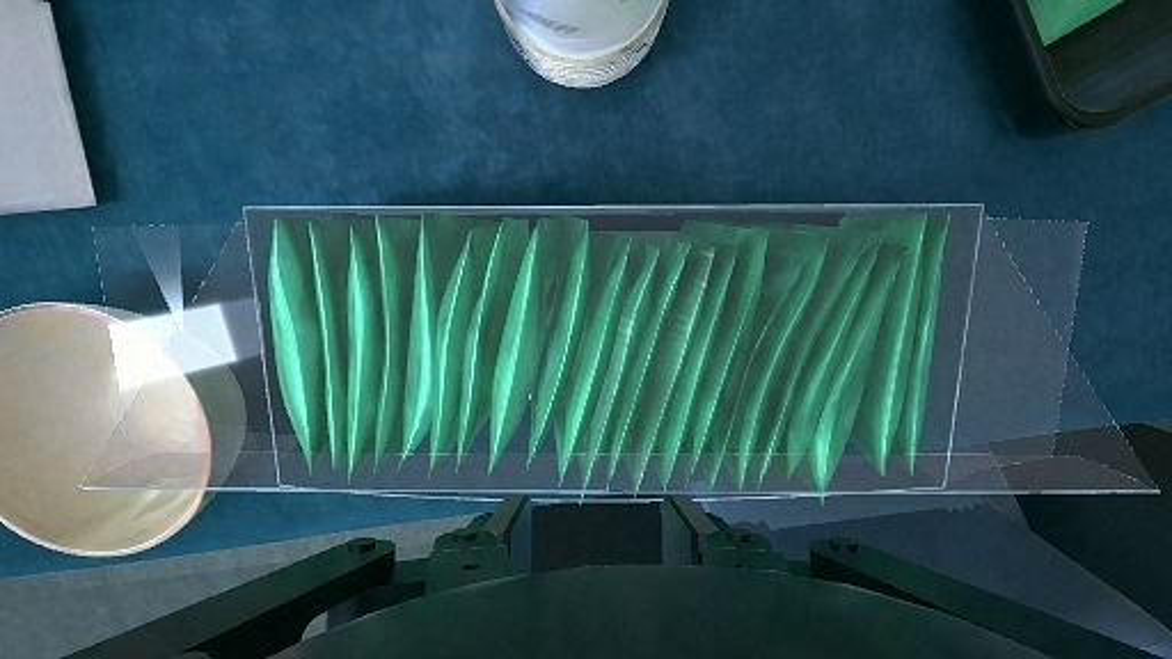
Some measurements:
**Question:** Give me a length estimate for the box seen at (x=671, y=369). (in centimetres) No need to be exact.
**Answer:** About 28 cm.

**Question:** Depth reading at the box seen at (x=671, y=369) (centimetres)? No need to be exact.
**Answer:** About 14 cm.

